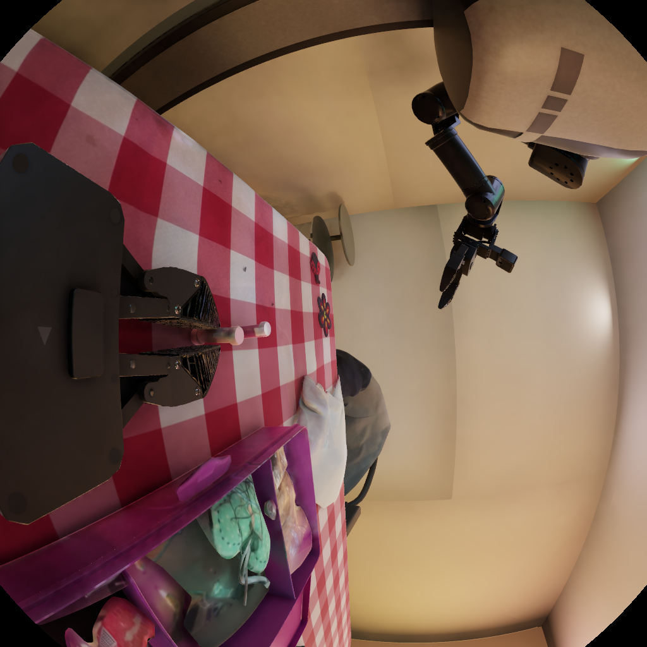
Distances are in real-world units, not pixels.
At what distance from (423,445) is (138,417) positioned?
6.420ft

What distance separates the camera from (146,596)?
0.093 metres

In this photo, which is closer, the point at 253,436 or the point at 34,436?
the point at 34,436

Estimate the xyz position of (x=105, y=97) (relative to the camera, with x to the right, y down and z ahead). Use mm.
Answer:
(-135, -139, 100)

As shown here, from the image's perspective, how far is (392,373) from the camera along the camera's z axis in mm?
1835

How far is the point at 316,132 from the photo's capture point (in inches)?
41.89

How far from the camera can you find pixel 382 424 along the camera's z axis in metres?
1.138

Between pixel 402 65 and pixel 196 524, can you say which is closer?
pixel 196 524

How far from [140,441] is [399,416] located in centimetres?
186.8

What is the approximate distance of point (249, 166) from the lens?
50.25 inches

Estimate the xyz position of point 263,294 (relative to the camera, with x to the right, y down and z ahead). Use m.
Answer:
(-0.064, -0.031, 0.301)

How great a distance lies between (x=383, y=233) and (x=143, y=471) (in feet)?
6.405

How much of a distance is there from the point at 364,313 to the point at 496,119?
1.698 meters

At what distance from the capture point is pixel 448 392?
1.720 metres

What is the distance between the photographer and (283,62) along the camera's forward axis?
0.666m

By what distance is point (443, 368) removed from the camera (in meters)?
1.737
